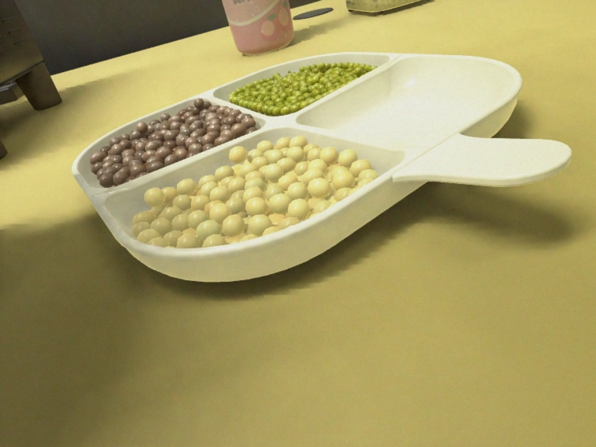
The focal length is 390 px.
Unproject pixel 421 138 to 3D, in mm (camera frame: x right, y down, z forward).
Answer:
(49, -34, 155)

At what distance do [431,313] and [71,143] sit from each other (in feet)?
0.898

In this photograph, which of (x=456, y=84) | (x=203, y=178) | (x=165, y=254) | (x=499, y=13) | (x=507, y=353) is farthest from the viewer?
(x=499, y=13)

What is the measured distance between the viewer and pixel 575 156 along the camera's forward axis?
0.126 m

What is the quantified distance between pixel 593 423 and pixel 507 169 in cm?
5.0

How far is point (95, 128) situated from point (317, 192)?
0.238m

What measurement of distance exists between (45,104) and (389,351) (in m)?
0.442

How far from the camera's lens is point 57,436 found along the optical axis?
8.3 centimetres

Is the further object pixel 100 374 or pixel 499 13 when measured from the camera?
pixel 499 13

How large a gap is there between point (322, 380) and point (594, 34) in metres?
0.258

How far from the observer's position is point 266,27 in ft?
1.219

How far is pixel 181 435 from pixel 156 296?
0.046 metres

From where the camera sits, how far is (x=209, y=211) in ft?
0.408

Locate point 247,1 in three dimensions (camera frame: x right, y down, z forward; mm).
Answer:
(-46, -206, 358)

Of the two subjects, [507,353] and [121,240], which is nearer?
[507,353]

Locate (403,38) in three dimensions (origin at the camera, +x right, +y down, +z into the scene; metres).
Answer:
(0.085, -0.150, 0.314)

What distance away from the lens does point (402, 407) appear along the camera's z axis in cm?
7.2

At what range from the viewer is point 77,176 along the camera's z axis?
15.6 cm

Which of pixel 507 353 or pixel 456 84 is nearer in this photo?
pixel 507 353

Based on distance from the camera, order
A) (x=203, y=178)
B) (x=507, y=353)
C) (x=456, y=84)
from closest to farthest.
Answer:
(x=507, y=353) < (x=203, y=178) < (x=456, y=84)

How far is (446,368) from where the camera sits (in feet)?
0.251

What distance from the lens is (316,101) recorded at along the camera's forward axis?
0.180 metres

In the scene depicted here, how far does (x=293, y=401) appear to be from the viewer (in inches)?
3.05
